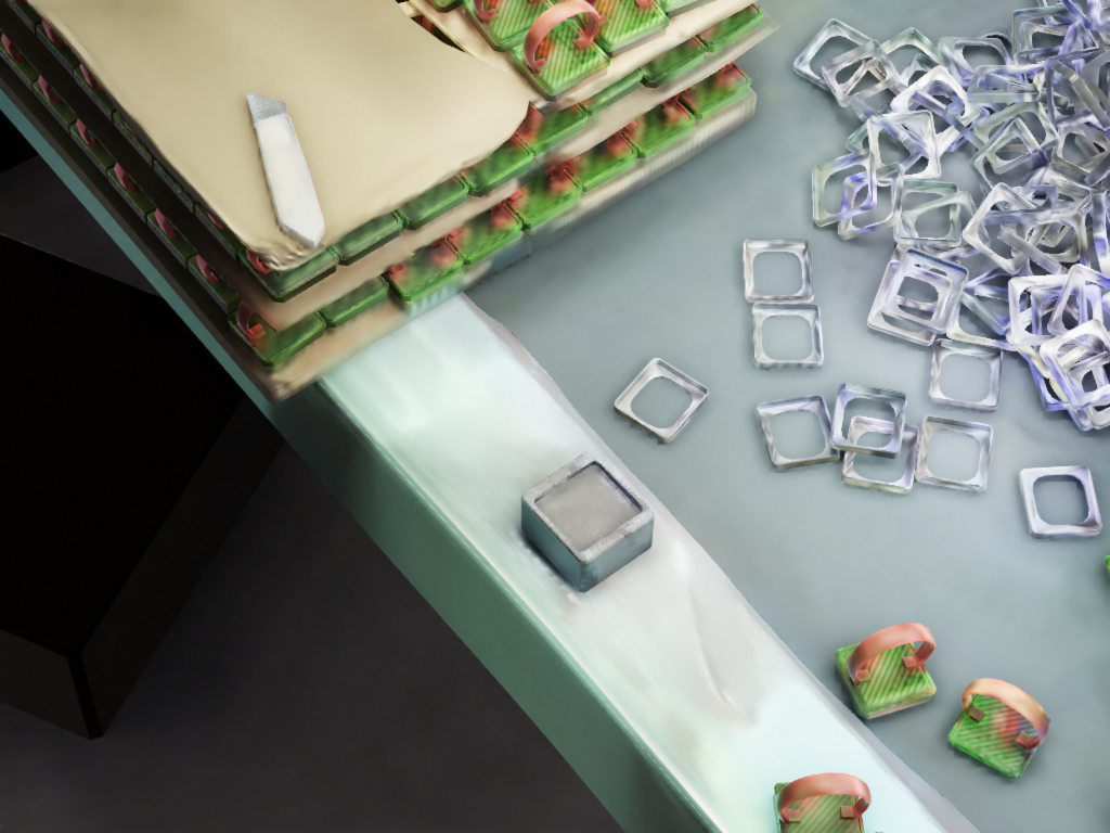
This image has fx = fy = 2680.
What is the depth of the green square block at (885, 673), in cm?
145.7
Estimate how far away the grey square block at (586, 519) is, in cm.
151.2
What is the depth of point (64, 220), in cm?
258.3
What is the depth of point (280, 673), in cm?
231.1
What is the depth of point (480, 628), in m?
1.571
